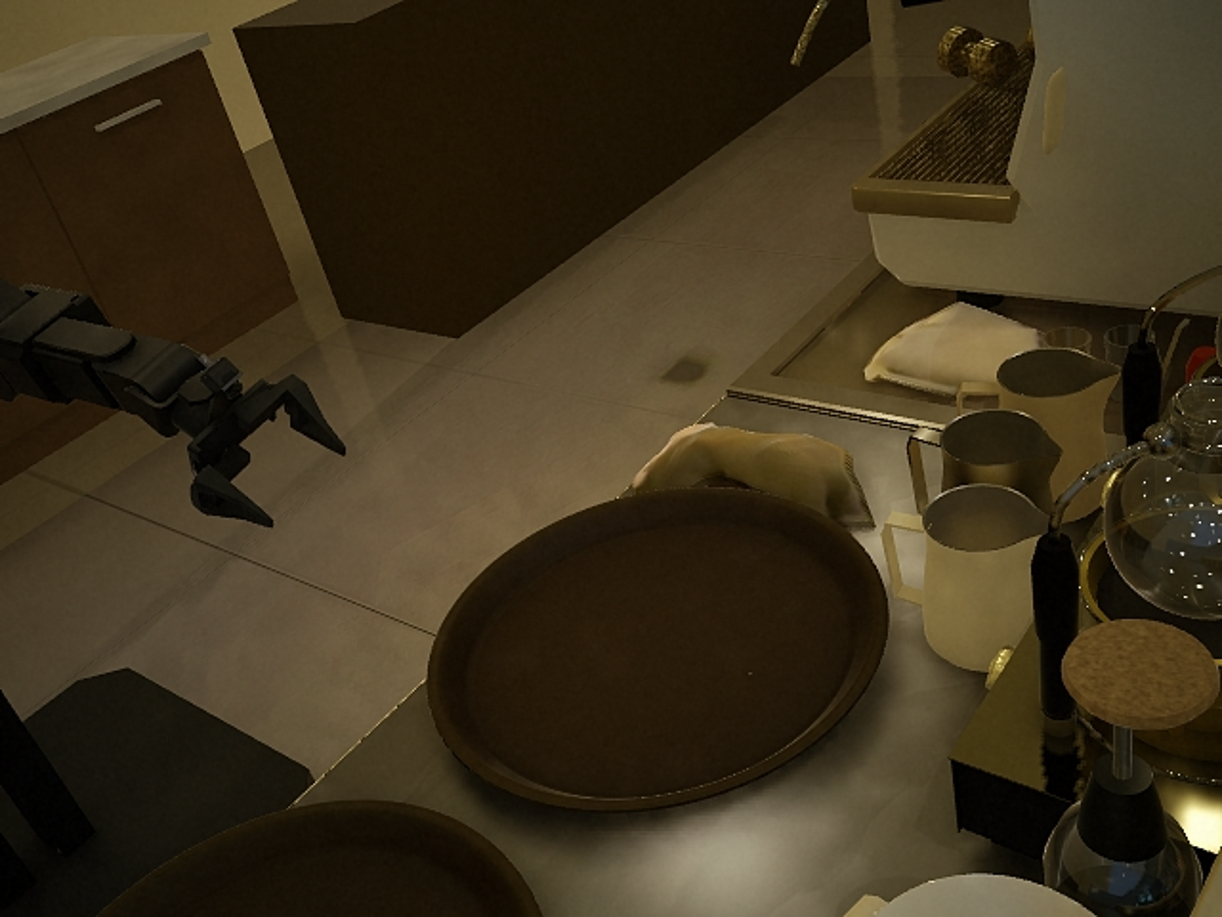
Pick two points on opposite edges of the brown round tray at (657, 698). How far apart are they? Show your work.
Actual span ≈ 34.2 cm
Edge pixels: (429, 707), (885, 593)
Apparent span = √((885 - 429)² + (707 - 593)²) = 470 px
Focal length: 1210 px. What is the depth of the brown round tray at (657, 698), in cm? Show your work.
Depth = focal length · actual span / apparent span = 1210 · 34.2 / 470 = 88.0 cm
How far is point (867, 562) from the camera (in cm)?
90.8
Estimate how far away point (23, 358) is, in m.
1.26
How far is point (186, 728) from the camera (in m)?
1.84
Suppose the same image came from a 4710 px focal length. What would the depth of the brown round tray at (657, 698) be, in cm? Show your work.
Depth = focal length · actual span / apparent span = 4710 · 34.2 / 470 = 342.7 cm
